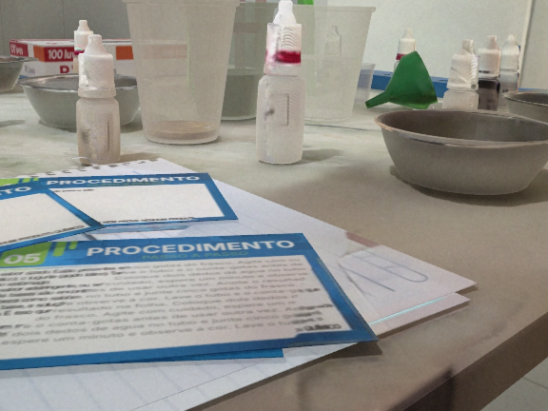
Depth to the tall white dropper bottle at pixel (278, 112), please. about 33.3 centimeters
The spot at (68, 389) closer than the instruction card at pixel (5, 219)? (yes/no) yes
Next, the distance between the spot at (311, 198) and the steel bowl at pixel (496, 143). about 8.2 centimeters
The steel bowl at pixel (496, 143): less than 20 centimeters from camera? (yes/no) no
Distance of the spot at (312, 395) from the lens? about 13.9 centimeters
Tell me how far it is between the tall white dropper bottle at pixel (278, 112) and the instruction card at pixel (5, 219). about 15.8 centimeters
